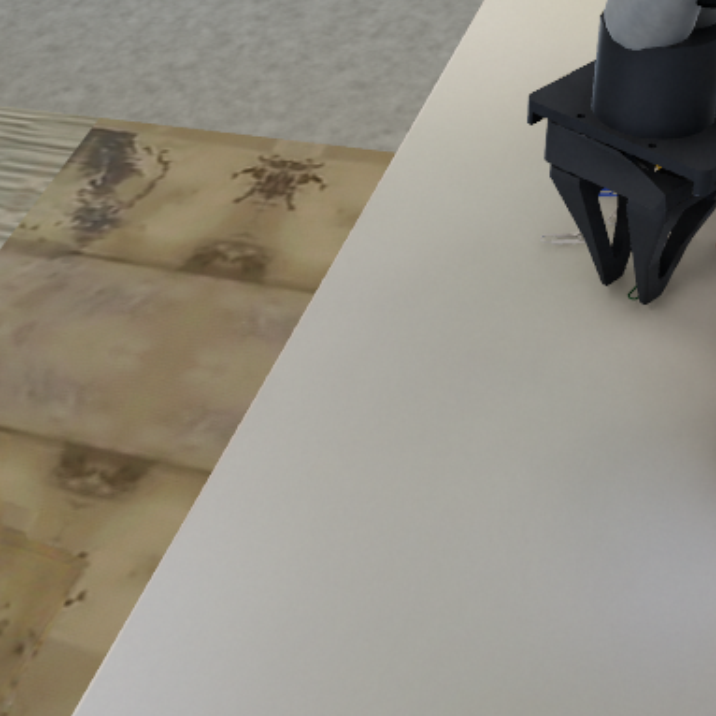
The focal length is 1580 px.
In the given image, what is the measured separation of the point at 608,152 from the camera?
72.6 centimetres

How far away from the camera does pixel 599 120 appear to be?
72.7 cm

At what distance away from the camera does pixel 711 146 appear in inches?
27.85

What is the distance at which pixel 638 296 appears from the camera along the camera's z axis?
0.793 metres

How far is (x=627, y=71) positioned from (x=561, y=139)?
0.052 meters

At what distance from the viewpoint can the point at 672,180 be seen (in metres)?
0.718

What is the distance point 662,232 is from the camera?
0.728 meters

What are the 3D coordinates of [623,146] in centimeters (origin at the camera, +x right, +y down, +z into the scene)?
(12.0, -9.5, 71.5)

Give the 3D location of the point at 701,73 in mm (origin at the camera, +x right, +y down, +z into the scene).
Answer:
(152, -125, 698)

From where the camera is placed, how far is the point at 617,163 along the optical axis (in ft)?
2.380

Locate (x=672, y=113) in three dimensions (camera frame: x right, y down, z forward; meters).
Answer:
(0.140, -0.109, 0.705)

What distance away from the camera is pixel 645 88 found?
70.0 cm

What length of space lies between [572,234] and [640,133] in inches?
4.92

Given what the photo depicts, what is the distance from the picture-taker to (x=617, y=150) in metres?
0.727
